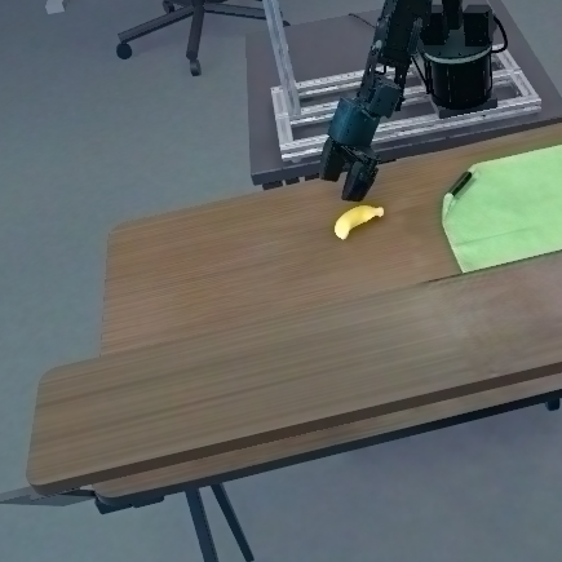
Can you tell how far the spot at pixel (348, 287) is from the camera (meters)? 0.967 metres from the camera.
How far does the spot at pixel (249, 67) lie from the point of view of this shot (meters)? The depth is 1.496 metres.
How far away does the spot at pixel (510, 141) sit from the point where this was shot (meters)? Approximately 1.115 metres.
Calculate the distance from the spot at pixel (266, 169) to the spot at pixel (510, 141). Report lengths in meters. Roughly 0.348 metres in a straight line.
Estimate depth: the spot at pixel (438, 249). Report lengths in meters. Close to 0.983 metres.
